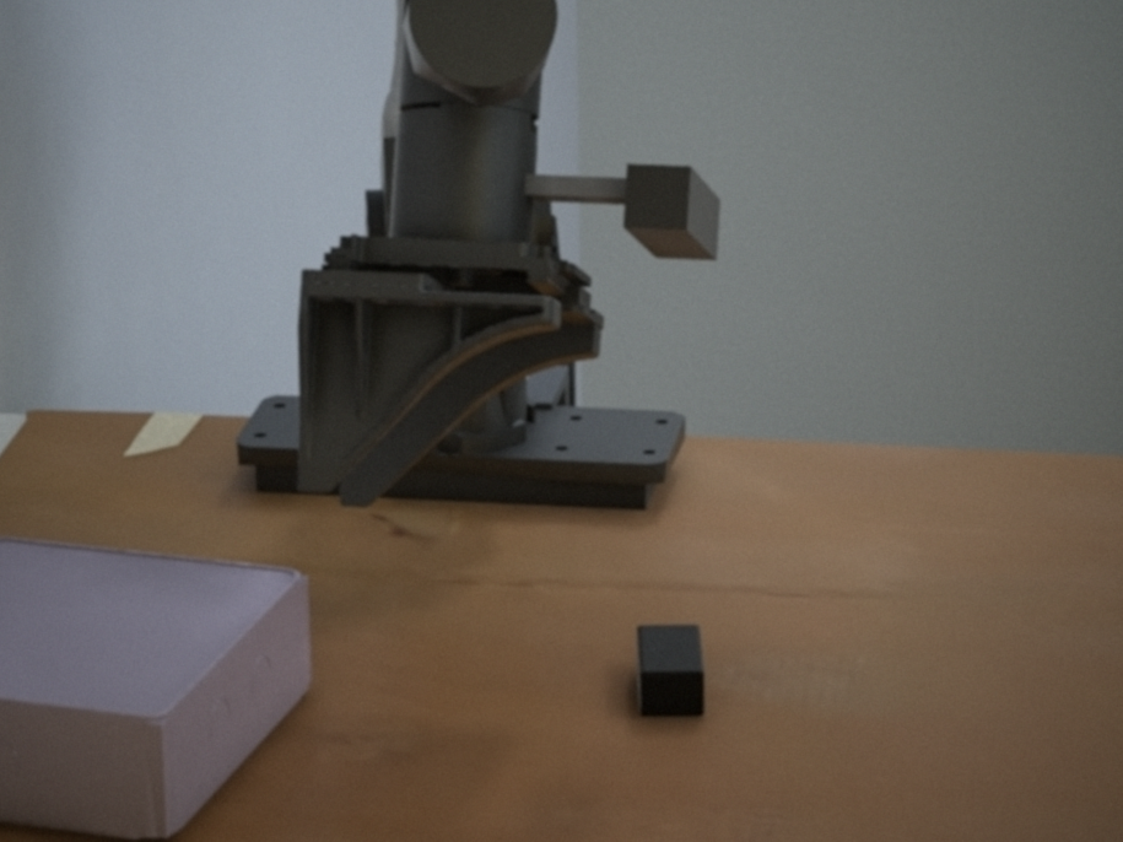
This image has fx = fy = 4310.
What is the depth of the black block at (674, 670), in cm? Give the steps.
True size: about 2.7 cm
Opposite edges: (636, 670), (704, 670)
Apparent size = 704 - 636 = 68 px
Distance = focal length * true size / apparent size = 4310 * 2.7 / 68 = 171.1 cm
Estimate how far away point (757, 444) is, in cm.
201.5
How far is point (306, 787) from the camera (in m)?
1.67
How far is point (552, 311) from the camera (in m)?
1.65
